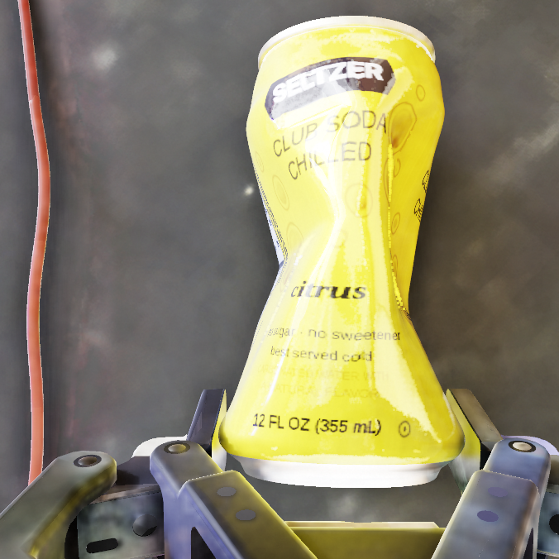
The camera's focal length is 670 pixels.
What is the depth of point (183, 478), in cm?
13.7
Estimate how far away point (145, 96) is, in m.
0.240
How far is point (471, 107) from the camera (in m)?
0.240
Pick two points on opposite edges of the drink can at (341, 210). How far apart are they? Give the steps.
Physical span ≈ 11.8 cm
Edges: (341, 16), (341, 487)
Span in the image = 487 − 16 = 471 px
